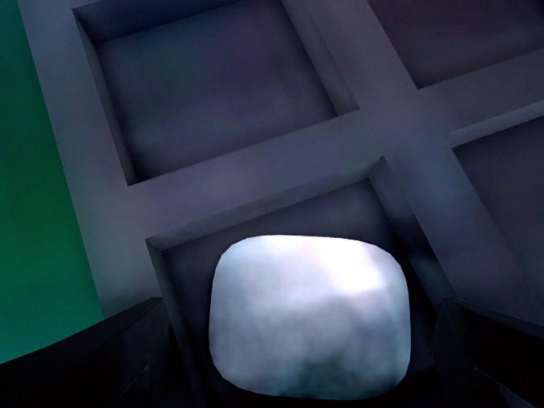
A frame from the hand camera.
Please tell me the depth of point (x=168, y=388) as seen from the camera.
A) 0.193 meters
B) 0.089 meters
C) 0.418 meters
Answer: B
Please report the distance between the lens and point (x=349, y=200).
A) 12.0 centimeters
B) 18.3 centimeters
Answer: A
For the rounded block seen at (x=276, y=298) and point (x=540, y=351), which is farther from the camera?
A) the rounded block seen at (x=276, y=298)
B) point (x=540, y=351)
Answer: A
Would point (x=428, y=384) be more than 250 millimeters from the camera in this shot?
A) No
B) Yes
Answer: A
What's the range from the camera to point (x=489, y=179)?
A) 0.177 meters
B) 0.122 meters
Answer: B
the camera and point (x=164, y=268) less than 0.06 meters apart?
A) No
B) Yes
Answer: A
